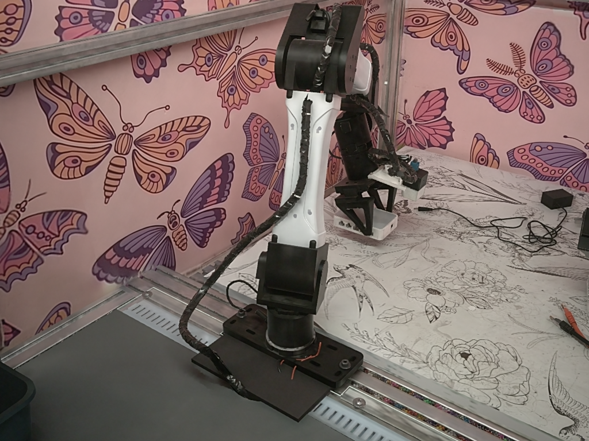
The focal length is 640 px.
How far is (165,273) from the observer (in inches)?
42.59

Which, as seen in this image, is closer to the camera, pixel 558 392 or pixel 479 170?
pixel 558 392

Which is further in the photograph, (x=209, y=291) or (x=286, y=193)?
(x=209, y=291)

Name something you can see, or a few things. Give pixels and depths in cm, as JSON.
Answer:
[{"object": "black network cable", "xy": [557, 319], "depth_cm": 93.8}]

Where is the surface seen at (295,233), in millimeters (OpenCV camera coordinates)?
(1, 16, 819)

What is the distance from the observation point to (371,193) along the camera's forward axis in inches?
45.75

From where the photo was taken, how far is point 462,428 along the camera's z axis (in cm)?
76.9

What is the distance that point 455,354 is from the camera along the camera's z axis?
0.891 meters

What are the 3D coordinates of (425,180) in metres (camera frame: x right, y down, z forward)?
(0.213, -0.066, 1.049)

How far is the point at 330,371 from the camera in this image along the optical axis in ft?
2.714

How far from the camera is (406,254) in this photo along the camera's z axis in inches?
44.22

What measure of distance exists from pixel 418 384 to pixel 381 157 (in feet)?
2.748

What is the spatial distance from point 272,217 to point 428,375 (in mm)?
296

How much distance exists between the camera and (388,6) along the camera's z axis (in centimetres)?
143.9

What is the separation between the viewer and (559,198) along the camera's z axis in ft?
4.128

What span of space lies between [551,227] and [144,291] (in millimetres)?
747

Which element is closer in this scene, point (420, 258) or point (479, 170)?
point (420, 258)

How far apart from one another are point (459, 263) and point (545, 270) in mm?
141
